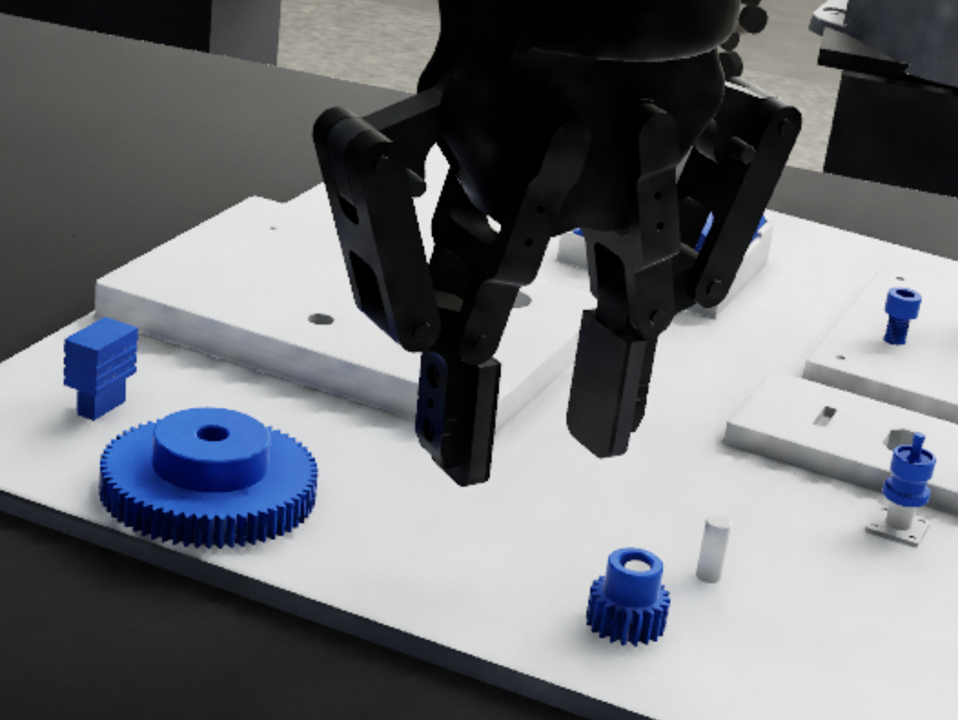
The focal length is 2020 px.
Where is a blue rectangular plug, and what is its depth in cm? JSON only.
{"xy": [102, 347], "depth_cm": 61.3}
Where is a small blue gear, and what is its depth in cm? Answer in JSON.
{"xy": [640, 602], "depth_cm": 55.4}
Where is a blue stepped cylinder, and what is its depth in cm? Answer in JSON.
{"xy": [911, 476], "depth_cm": 62.3}
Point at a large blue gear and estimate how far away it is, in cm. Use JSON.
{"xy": [210, 487], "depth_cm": 57.7}
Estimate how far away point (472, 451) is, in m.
0.529
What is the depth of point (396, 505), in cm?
60.6
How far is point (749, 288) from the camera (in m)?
0.797
